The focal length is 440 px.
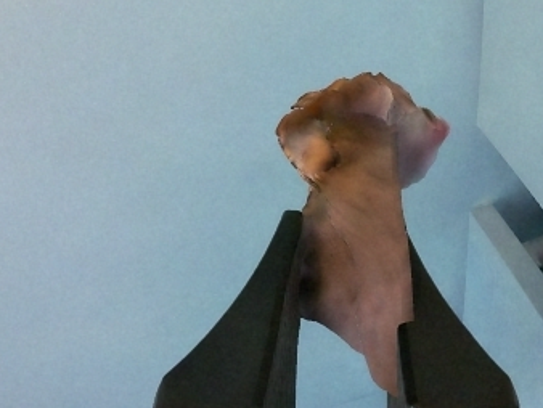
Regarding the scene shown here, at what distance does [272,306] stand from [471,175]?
42.6 centimetres

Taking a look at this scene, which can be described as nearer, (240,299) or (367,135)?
(240,299)

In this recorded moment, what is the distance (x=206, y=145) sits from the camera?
37.7 cm

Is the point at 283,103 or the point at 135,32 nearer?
the point at 135,32

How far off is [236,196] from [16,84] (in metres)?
0.230

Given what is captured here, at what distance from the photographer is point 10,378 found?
0.668m

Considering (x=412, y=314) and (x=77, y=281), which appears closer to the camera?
(x=412, y=314)

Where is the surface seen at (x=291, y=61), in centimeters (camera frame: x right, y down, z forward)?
(1.4, -11.1, 32.9)

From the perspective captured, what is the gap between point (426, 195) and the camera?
468mm

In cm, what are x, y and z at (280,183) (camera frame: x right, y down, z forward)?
(0.9, -1.9, 42.3)

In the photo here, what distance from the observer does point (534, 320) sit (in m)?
0.380

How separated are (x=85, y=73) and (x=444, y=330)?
0.316 meters

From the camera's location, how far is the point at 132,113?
342 millimetres

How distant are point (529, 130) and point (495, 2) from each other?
109 mm

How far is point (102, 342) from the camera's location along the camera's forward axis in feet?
1.968

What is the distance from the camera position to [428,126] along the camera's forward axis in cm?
16.7

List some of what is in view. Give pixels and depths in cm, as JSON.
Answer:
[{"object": "ragged reddish-brown scrap", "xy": [381, 135], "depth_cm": 14.3}]

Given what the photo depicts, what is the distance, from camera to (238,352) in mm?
88
